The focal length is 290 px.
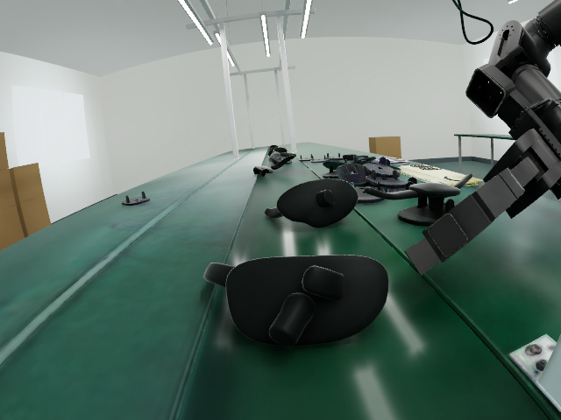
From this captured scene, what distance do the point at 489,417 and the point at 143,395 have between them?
0.690 feet

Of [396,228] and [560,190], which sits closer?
[560,190]

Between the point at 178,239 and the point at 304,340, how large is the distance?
32.9cm

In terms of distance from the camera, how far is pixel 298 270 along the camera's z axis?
0.210m

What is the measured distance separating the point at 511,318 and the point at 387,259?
0.541 ft

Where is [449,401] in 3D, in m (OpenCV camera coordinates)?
(0.098, 0.111, 0.122)

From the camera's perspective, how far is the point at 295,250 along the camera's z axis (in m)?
0.377

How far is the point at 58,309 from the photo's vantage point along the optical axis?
249mm

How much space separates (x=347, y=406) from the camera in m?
0.138

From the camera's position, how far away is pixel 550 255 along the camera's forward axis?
233mm

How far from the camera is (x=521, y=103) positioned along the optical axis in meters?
0.221

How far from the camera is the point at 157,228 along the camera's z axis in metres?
0.535

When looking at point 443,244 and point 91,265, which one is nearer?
point 443,244

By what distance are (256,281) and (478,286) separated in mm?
203

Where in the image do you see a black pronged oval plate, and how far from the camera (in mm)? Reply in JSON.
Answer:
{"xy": [357, 294], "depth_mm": 198}

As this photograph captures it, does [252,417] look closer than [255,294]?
Yes

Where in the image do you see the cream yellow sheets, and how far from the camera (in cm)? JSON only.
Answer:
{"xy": [434, 173], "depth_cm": 74.2}

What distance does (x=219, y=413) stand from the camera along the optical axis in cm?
14.1

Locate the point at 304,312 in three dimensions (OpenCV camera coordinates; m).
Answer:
(0.016, 0.070, 0.188)
